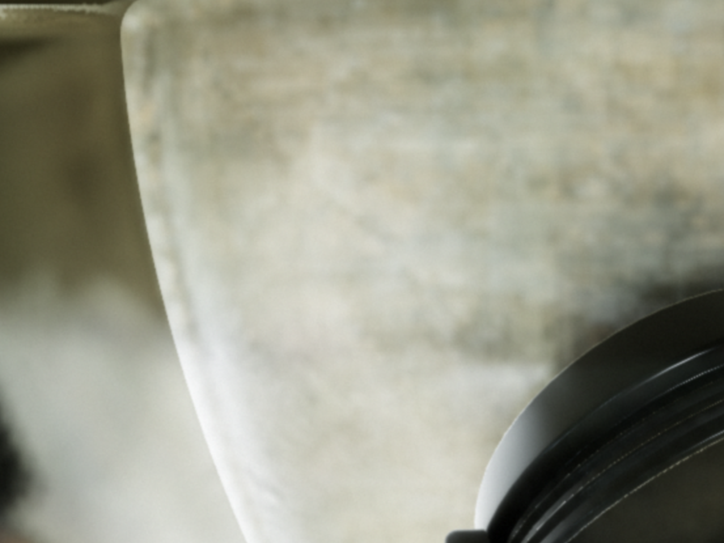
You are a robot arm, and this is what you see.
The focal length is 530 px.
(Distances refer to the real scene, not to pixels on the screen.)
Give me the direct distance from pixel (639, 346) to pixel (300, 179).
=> 7.4 centimeters
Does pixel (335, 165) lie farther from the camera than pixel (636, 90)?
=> Yes
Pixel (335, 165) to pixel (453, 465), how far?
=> 7.5 centimeters
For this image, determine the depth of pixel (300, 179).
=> 11.1 centimeters
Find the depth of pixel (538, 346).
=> 10.4 centimeters
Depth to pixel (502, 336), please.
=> 10.6 centimeters
